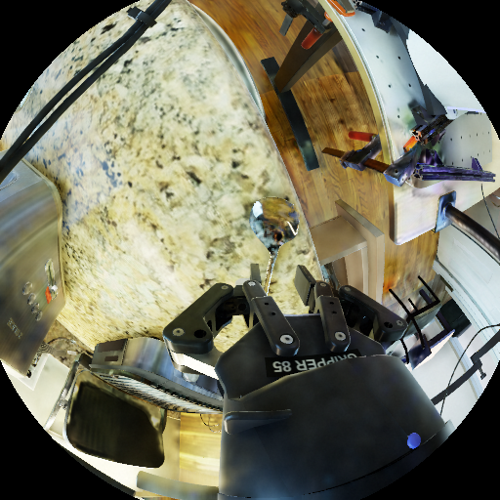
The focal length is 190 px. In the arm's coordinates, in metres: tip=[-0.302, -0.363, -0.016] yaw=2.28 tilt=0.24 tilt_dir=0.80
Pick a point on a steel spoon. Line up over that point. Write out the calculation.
Steel spoon: pixel (276, 222)
Where the gripper would land: (274, 263)
Gap right in the image ≈ -0.001 m
Gap up in the image ≈ 0.040 m
Image right, in the arm's axes = (cos(yaw), sin(yaw)) = (cos(2.28), sin(2.28)) = (-0.651, 0.759)
Image up, in the arm's axes = (-sin(yaw), cos(yaw)) = (-0.759, -0.651)
Move = gap right × image right + gap up × image up = -0.001 × (-0.651, 0.759) + 0.040 × (-0.759, -0.651) = (-0.030, -0.027) m
Target = tip + move = (-0.302, -0.363) + (-0.030, -0.027) = (-0.332, -0.390) m
Length of the move = √((-0.030)² + (-0.027)²) = 0.040 m
Lined up before the move (within 0.02 m)? 0.040 ≥ 0.02, so no
